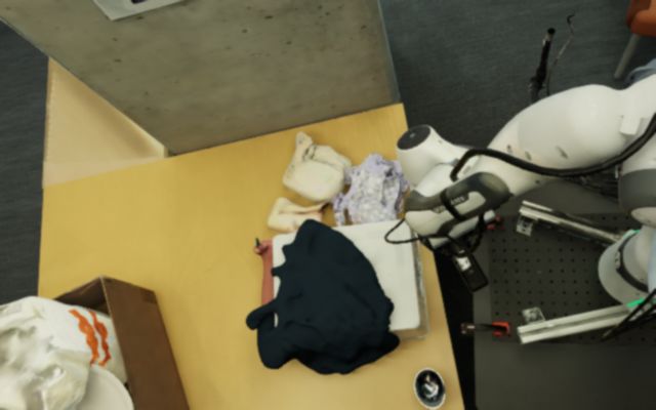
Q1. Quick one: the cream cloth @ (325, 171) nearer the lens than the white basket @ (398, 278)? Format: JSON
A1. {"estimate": false}

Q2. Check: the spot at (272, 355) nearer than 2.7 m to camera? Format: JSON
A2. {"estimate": true}

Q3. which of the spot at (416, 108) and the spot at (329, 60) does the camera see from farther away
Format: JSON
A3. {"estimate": "spot at (416, 108)"}

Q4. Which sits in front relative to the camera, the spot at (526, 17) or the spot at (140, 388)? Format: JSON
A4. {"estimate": "spot at (140, 388)"}

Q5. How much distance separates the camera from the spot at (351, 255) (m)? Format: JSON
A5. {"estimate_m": 1.32}

